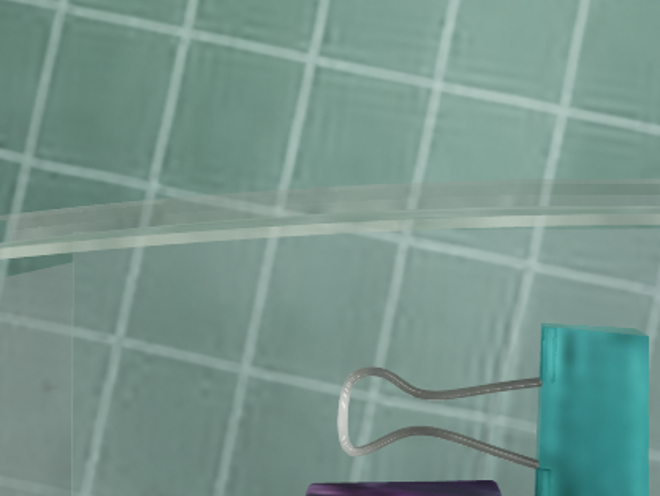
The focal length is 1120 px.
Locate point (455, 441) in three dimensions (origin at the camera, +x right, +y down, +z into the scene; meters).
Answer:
(0.022, 0.034, 0.199)

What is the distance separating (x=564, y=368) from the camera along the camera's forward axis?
0.643 feet

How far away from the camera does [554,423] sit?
197 mm

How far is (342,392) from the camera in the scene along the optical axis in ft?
0.657

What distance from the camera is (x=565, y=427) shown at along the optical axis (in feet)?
0.644

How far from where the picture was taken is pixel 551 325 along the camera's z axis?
198 mm

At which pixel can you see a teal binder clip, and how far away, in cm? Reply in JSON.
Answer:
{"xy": [608, 454], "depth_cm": 19.4}

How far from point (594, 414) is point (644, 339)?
0.052 ft

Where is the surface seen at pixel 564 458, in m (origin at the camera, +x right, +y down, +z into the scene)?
(0.041, 0.036, 0.197)

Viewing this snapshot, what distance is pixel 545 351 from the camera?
196 mm

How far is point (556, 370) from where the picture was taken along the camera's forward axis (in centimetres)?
19.7

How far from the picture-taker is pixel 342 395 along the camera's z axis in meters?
0.200
